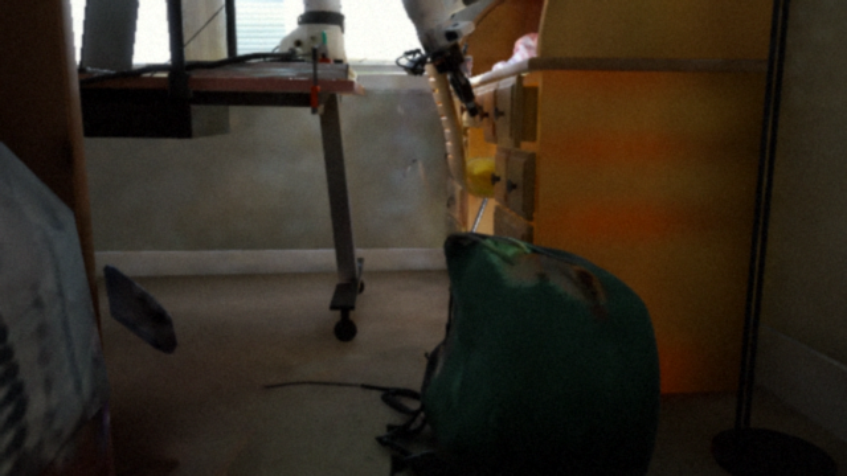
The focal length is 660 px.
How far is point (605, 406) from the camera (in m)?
0.988
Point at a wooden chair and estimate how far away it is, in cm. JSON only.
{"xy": [457, 172], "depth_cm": 183.4}
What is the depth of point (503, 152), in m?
1.603
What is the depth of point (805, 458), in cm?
115.3
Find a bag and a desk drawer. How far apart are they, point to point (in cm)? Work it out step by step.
Bag: pixel (560, 373), depth ≈ 99.4 cm
Desk drawer: pixel (512, 111), depth ≈ 135.0 cm
Offset across the image ≈ 46.4 cm
Depth offset = 135.0 − 99.4 = 35.6 cm
Distance = √(offset across the image² + depth offset²) = √(46.4² + 35.6²) = 58.5 cm
